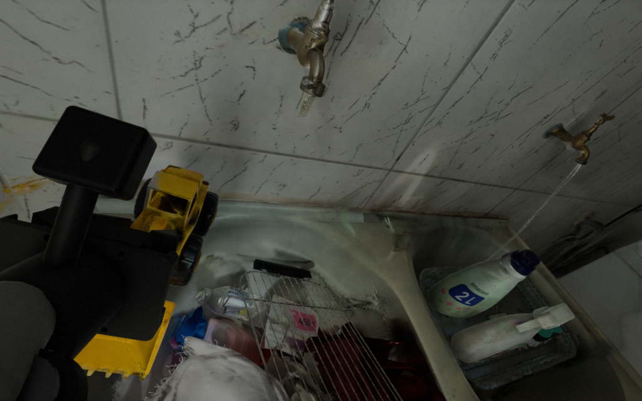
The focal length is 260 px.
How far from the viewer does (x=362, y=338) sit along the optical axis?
52.5 centimetres

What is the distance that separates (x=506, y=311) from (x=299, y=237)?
59.6 cm

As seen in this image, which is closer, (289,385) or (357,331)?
(289,385)

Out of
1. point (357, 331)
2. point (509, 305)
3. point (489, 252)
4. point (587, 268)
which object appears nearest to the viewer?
point (357, 331)

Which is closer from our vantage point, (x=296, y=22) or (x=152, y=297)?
(x=152, y=297)

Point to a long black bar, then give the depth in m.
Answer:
[303, 274], 0.602 m

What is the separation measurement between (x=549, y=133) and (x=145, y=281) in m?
0.822

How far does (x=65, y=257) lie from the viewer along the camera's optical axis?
140 millimetres

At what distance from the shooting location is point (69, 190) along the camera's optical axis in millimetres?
138

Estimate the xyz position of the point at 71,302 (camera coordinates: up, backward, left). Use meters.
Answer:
(-0.051, -0.131, 0.124)

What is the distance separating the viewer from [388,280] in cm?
55.6

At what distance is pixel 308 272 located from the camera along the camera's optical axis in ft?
2.023

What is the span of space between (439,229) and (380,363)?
41.1 cm

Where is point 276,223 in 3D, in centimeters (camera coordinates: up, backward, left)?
(-4.8, -55.5, 9.5)

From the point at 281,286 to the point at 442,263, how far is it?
0.534 m

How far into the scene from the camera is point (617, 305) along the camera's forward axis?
3.838 ft

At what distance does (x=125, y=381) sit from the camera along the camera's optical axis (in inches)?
13.03

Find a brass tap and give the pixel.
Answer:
[565, 139]

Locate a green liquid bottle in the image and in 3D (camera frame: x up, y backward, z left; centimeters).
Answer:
(478, 290), at (-18.4, -53.8, -32.3)

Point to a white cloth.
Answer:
(219, 378)

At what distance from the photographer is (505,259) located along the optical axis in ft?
1.683
